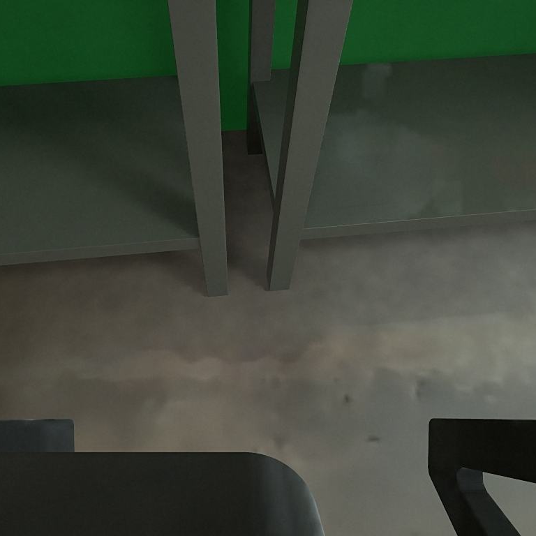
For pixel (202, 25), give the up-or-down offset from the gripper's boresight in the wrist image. Up 22.4 centimeters
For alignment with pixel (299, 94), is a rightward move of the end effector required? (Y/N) Y
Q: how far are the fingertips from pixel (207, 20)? 33.1 centimeters
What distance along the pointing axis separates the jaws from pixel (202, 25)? 24.3 centimeters
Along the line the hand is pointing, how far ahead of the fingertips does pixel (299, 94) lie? 30.8 centimeters
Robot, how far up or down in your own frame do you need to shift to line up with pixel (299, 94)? Up 19.3 centimeters
